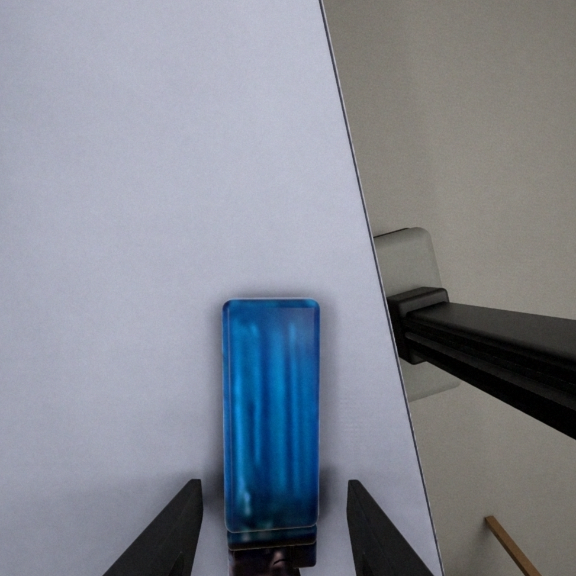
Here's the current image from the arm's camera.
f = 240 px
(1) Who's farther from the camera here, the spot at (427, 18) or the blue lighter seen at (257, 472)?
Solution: The spot at (427, 18)
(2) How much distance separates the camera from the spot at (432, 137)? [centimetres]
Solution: About 84.3 centimetres
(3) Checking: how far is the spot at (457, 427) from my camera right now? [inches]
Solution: About 35.7 inches
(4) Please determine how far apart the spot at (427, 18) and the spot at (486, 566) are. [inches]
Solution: About 78.5 inches
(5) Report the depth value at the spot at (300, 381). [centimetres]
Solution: About 6.7 centimetres
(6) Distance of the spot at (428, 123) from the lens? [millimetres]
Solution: About 839 millimetres
